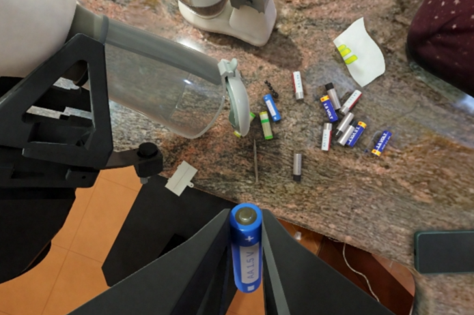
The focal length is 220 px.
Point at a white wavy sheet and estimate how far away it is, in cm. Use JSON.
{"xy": [368, 58], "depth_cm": 40.3}
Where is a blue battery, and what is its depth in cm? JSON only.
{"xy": [242, 234], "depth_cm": 8.5}
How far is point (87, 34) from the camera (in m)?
0.145
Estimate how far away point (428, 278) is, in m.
0.409
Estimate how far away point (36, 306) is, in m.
1.223
